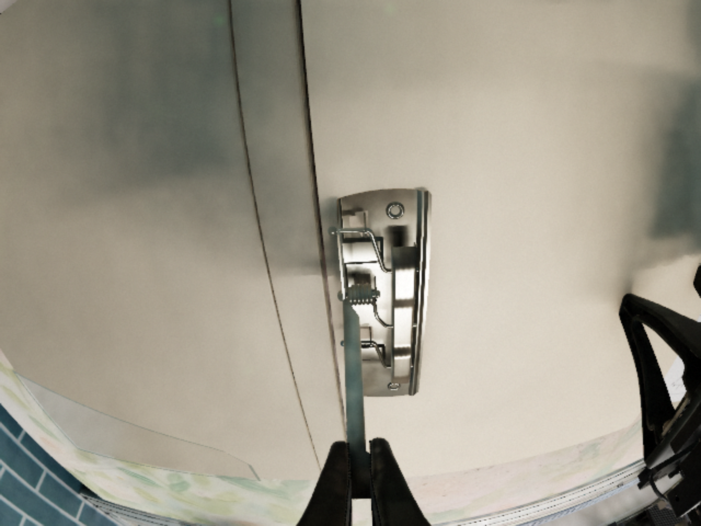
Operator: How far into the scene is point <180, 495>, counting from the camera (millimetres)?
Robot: 251 millimetres from the camera.
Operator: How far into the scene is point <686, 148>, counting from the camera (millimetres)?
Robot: 92 millimetres from the camera.
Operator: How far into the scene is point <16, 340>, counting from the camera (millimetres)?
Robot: 144 millimetres from the camera.
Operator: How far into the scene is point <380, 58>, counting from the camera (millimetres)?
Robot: 86 millimetres from the camera.
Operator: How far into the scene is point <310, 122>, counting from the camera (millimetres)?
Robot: 99 millimetres from the camera.
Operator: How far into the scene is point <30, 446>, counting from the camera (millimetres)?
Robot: 265 millimetres from the camera.
